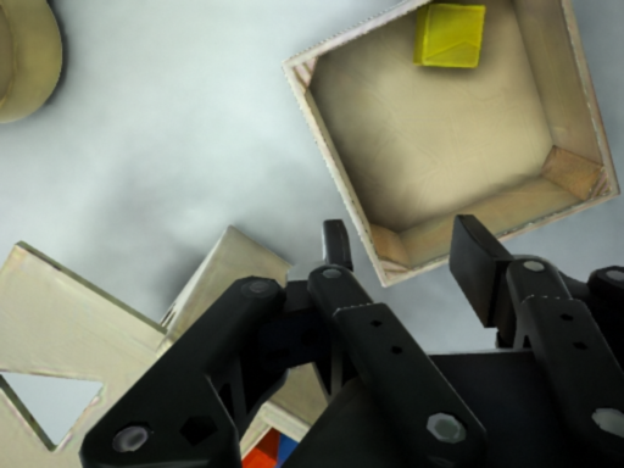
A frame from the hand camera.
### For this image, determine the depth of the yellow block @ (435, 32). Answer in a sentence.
The yellow block @ (435, 32) is at a depth of 25.0 cm.

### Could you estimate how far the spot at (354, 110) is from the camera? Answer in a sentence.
The camera's distance to the spot at (354, 110) comes out to 29.2 cm.

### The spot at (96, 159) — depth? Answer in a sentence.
From the viewpoint of this photo, the spot at (96, 159) is 31.0 cm away.

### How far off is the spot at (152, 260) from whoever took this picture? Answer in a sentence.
The photo places the spot at (152, 260) at a depth of 33.4 cm.

